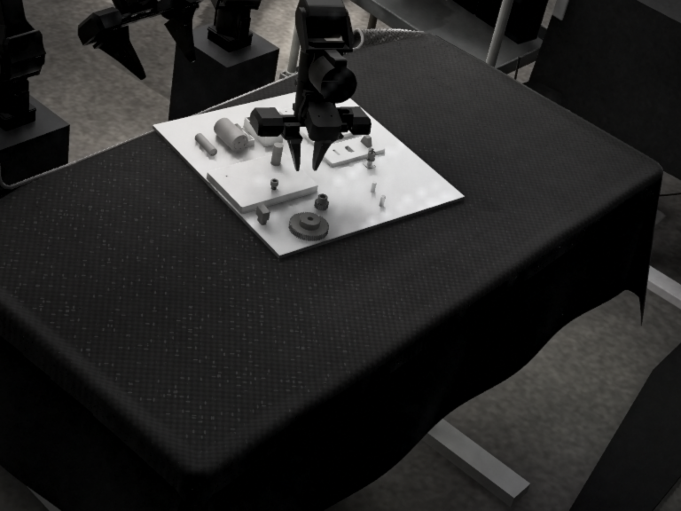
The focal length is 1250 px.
measured depth of the large grey gear located at (318, 231) (meters)	1.96
d(the large grey gear located at (318, 231), the large grey cylinder located at (241, 141)) (meters)	0.25
lens-to-large grey cylinder located at (241, 141) distance (meters)	2.10
